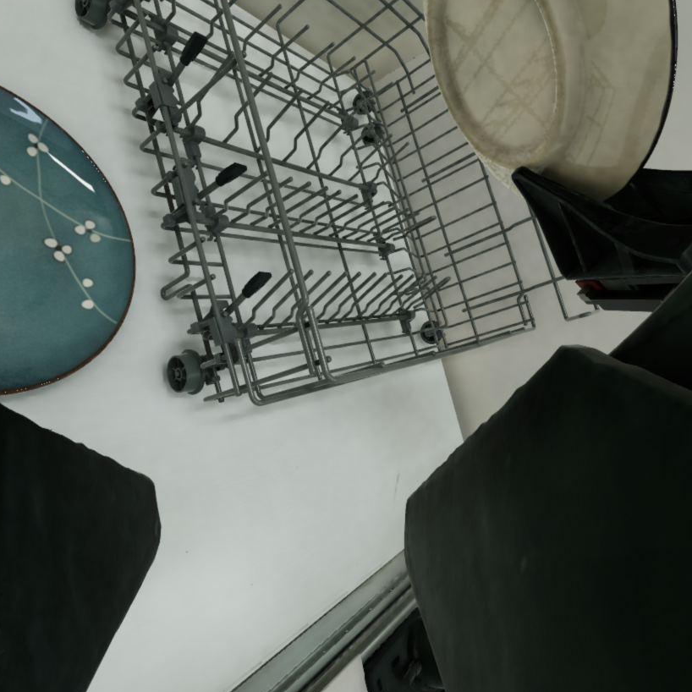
how far between the grey wire dish rack at x=182, y=178 and the spot at x=40, y=359
Reply in plain English.
It's about 161 millimetres.
Along the optical axis, what's the offset from the spot at x=633, y=169 to the spot at x=196, y=588? Reply in plain English.
Around 101 millimetres, I think.
Okay, how far behind the spot at x=40, y=359 does the spot at x=192, y=329 sit? Reply in plain English.
About 63 millimetres further away.
Looking at this photo, what's the depth of the grey wire dish rack at x=182, y=178? Reply in plain English.
The grey wire dish rack at x=182, y=178 sits about 366 millimetres away.
Could you tell me how far apart the spot at x=633, y=169 and the spot at x=192, y=329 really are? Reply in plain English.
Around 298 millimetres, point to point.
Estimate the distance from the camera to the spot at x=332, y=599. Reply in plain English.
Its depth is about 501 millimetres.
Depth to the spot at x=8, y=33, please. Reply in plain English.
It's about 370 millimetres away.
